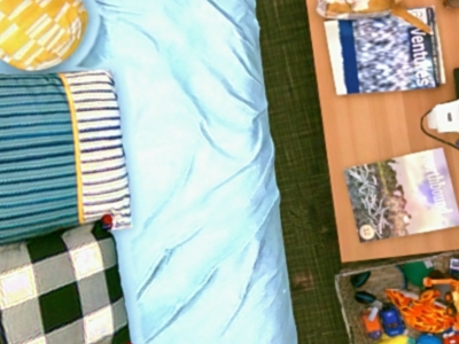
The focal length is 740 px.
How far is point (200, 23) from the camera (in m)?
2.04
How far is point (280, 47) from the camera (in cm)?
243.8
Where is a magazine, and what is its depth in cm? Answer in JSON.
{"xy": [387, 202], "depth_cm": 188.5}
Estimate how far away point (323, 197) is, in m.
2.38
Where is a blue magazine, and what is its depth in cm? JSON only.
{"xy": [357, 54], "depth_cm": 191.7}
